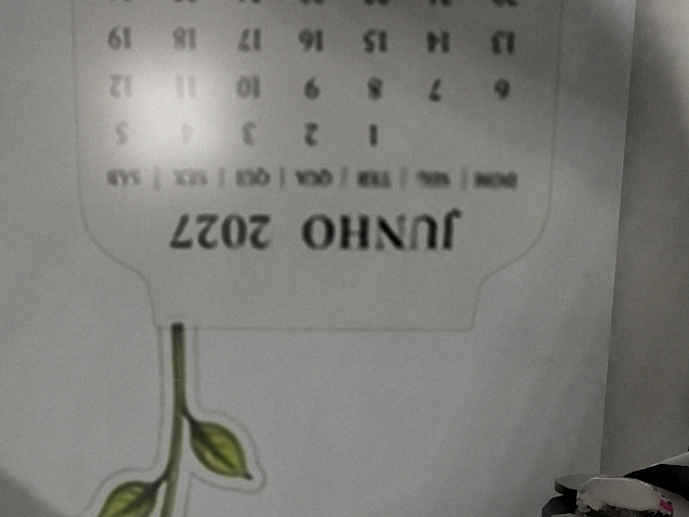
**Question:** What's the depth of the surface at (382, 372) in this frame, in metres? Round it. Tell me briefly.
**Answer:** Relative to the camera, the surface at (382, 372) sits at a depth of 0.12 m.

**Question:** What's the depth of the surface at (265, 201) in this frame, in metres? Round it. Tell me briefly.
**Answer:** Relative to the camera, the surface at (265, 201) sits at a depth of 0.12 m.

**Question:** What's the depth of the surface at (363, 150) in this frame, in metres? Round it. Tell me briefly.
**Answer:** Relative to the camera, the surface at (363, 150) sits at a depth of 0.12 m.

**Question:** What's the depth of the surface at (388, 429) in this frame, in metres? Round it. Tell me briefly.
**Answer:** Relative to the camera, the surface at (388, 429) sits at a depth of 0.13 m.

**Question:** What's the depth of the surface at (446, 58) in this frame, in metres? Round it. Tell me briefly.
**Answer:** Relative to the camera, the surface at (446, 58) sits at a depth of 0.12 m.

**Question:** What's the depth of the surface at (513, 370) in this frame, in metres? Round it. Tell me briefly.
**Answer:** Relative to the camera, the surface at (513, 370) sits at a depth of 0.13 m.

